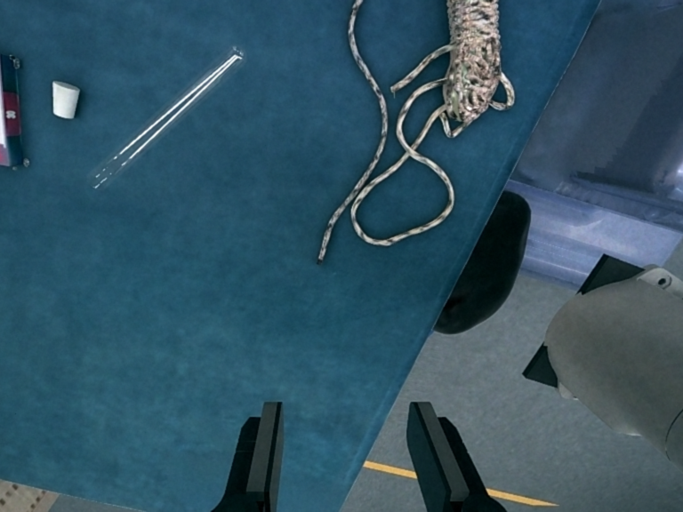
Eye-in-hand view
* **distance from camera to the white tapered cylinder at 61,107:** 30.0 centimeters
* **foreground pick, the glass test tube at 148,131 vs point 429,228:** the glass test tube at 148,131
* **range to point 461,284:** 64.8 centimeters
